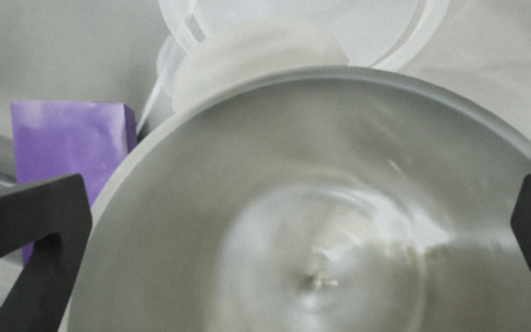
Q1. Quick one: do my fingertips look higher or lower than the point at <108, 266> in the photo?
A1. Higher

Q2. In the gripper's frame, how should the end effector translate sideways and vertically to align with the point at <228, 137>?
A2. 24 mm left / 20 mm down

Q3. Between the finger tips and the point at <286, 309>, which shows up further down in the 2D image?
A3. The point at <286, 309>

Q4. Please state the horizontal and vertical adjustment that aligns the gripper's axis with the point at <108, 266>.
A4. 67 mm left / 55 mm down

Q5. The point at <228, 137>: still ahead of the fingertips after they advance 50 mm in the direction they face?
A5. Yes

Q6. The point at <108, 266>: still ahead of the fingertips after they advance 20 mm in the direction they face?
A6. Yes

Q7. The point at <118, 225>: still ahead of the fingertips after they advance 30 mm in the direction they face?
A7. Yes

